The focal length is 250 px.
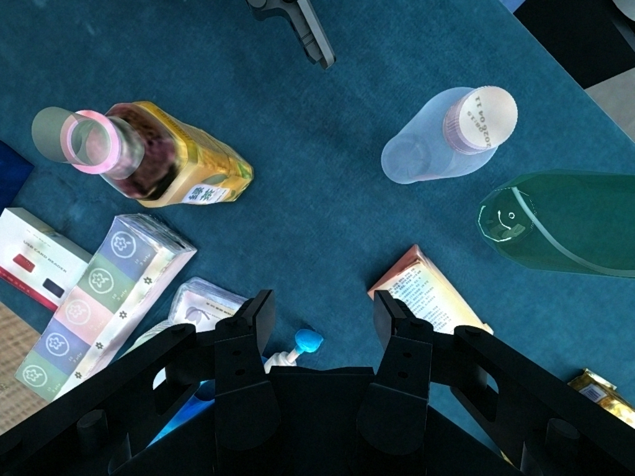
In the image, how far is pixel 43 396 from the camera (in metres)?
0.323

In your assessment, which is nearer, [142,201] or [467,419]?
[142,201]

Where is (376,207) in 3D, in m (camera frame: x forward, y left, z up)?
(0.311, -0.073, 0.038)

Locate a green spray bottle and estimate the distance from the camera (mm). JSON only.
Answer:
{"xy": [542, 206], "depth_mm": 204}

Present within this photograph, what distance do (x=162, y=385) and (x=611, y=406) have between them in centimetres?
45.1

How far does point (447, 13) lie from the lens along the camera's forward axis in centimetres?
27.7

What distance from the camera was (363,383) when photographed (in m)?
0.069

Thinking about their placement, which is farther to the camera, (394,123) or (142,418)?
(394,123)

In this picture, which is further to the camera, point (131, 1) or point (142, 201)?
point (131, 1)

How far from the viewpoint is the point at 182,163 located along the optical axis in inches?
6.74

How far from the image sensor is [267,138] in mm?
307

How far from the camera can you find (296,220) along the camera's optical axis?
1.047 feet

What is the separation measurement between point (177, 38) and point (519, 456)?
0.428 metres

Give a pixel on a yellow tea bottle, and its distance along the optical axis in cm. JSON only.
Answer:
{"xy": [133, 164], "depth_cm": 15.1}

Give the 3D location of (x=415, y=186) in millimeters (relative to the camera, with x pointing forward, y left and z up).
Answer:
(305, -118, 62)

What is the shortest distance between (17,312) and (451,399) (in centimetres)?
61.7

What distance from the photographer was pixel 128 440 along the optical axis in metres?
0.062

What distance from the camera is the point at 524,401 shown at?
66 mm

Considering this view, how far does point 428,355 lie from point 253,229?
0.918 ft
